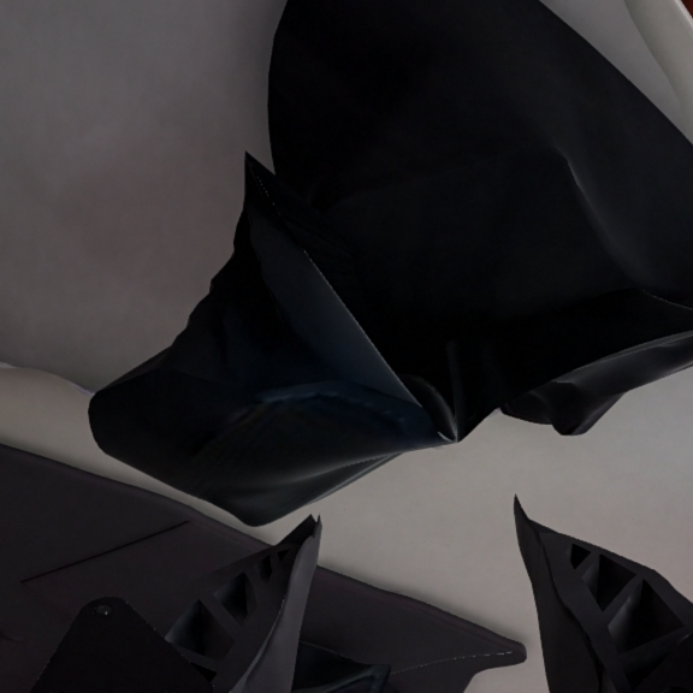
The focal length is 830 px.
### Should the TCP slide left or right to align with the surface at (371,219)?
Left

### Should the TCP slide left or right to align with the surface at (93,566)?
Left

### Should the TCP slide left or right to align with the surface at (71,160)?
Left

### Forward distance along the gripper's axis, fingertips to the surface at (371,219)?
About 7.6 centimeters

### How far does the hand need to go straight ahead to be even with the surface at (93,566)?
About 22.8 centimeters

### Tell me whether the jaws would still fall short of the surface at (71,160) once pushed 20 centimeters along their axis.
No

